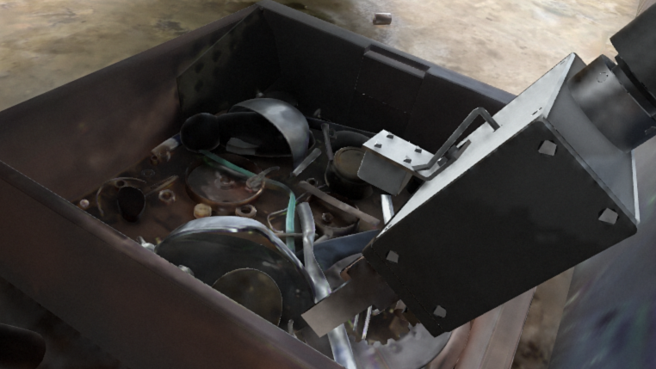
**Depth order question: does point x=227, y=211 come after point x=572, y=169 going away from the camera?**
yes

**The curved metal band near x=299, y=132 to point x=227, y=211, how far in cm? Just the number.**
8.5

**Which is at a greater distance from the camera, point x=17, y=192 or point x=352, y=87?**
point x=352, y=87

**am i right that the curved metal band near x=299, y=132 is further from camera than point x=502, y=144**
yes

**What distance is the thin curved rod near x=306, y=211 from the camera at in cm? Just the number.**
37.0

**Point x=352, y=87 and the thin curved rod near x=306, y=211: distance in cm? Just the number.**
14.9

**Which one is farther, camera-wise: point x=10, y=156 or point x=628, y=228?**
point x=10, y=156

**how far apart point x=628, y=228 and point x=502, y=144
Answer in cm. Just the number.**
4.3

